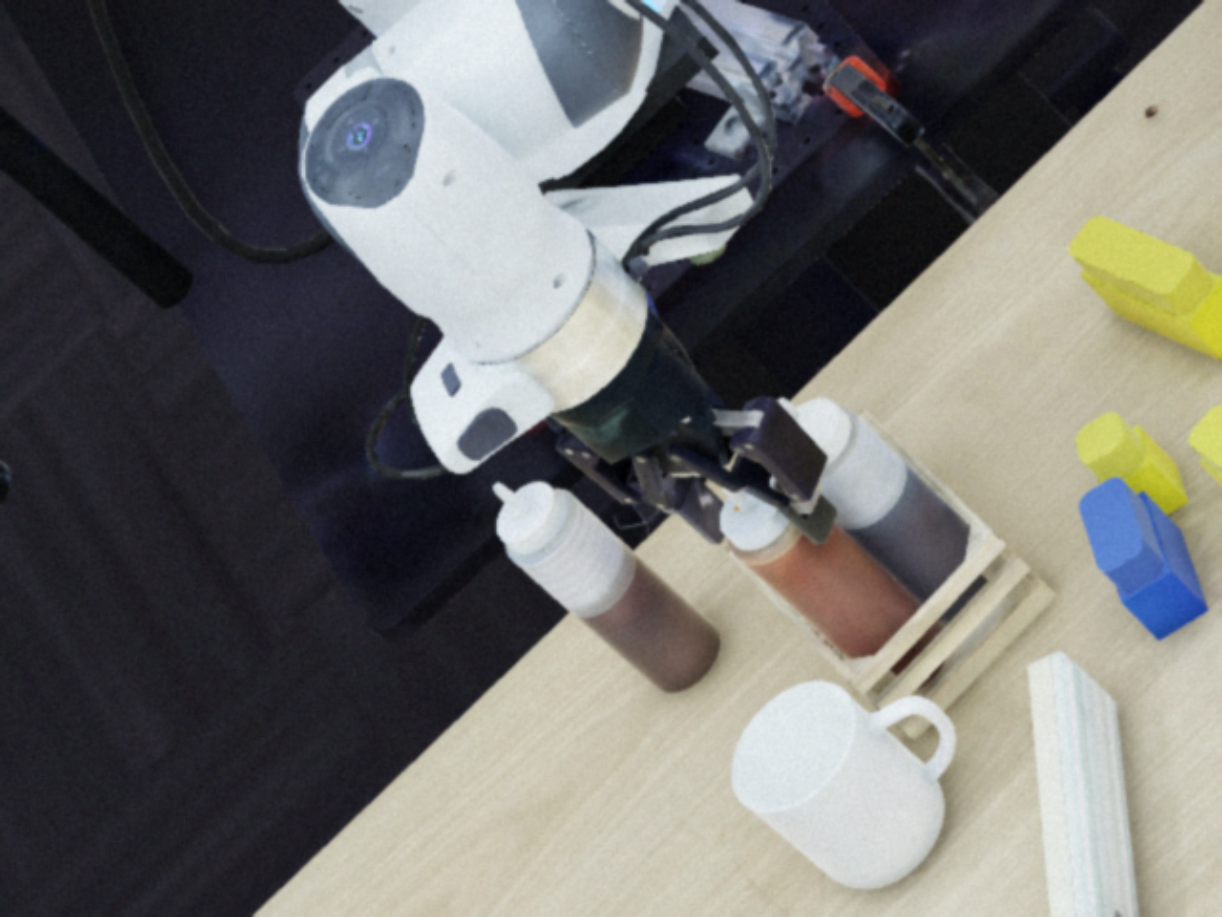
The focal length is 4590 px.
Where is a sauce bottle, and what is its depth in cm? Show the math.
Location: (665, 648)
Opposite edges: (589, 628), (647, 564)
Span in the image = sqrt((647 - 589)^2 + (628 - 564)^2) = 86 px
Actual span: about 4.8 cm
Distance from the camera = focal length * actual span / span in the image = 4590 * 4.8 / 86 = 256.2 cm
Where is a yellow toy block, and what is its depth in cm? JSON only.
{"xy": [1156, 283], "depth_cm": 243.5}
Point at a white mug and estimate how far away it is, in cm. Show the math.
Location: (844, 810)
Opposite edges: (731, 766), (943, 801)
Span in the image = sqrt((943 - 731)^2 + (801 - 766)^2) = 215 px
Actual span: about 11.2 cm
Distance from the camera = focal length * actual span / span in the image = 4590 * 11.2 / 215 = 239.1 cm
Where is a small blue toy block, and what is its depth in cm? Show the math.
Location: (1140, 547)
Opposite edges: (1099, 485), (1186, 624)
Span in the image = sqrt((1186 - 1099)^2 + (624 - 485)^2) = 164 px
Actual span: about 8.4 cm
Distance from the camera = focal length * actual span / span in the image = 4590 * 8.4 / 164 = 235.1 cm
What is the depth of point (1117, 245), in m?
2.471
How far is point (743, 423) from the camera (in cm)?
229.4
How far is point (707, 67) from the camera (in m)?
2.234
